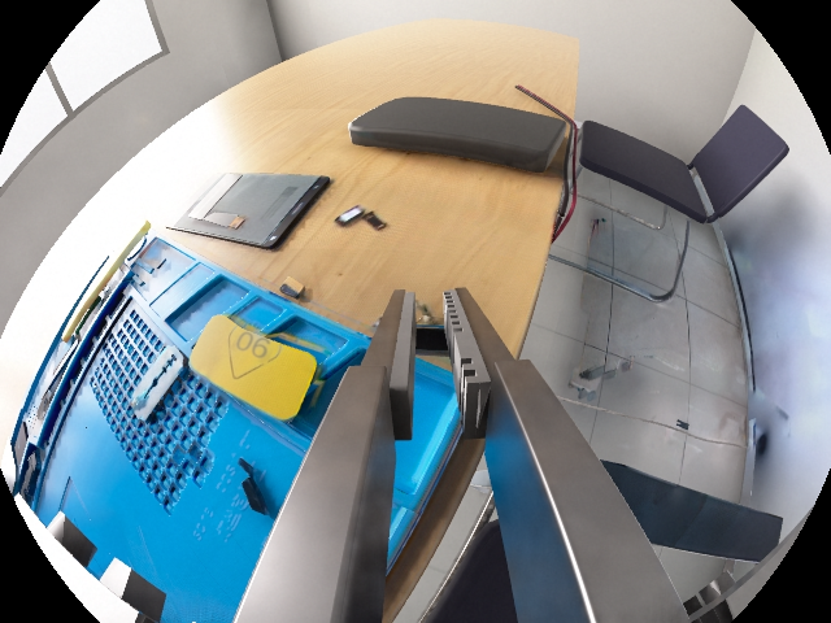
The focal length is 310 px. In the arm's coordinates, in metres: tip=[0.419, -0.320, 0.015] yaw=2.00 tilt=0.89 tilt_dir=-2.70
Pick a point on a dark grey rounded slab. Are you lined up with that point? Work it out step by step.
Dark grey rounded slab: pixel (522, 147)
Going straight down, the gripper lands at: (431, 343)
Error right in the picture ≈ 0.066 m
Error up in the picture ≈ 0.126 m
Picture right, in the arm's axes = (cos(yaw), sin(yaw)) = (cos(2.00), sin(2.00)) = (-0.416, 0.909)
Picture up, in the arm's axes = (-sin(yaw), cos(yaw)) = (-0.909, -0.416)
Move = error right · picture right + error up · picture up = 0.066 · (-0.416, 0.909) + 0.126 · (-0.909, -0.416) = (-0.142, 0.008) m
New position = tip + move = (0.419, -0.320) + (-0.142, 0.008) = (0.277, -0.312) m
Length of the move = √((-0.142)² + 0.008²) = 0.142 m
Lined up (within 0.02 m)? 0.142 ≥ 0.02, so no
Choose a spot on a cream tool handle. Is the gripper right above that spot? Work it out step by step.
Cream tool handle: pixel (116, 262)
Going straight down, the gripper lands at: (431, 343)
Error right in the picture ≈ -0.224 m
Error up in the picture ≈ 0.059 m
Picture right, in the arm's axes = (cos(yaw), sin(yaw)) = (cos(2.00), sin(2.00)) = (-0.416, 0.909)
Picture up, in the arm's axes = (-sin(yaw), cos(yaw)) = (-0.909, -0.416)
Move = error right · picture right + error up · picture up = -0.224 · (-0.416, 0.909) + 0.059 · (-0.909, -0.416) = (0.040, -0.228) m
New position = tip + move = (0.419, -0.320) + (0.040, -0.228) = (0.459, -0.548) m
Length of the move = √(0.040² + (-0.228)²) = 0.231 m
Lined up (within 0.02 m)? 0.231 ≥ 0.02, so no
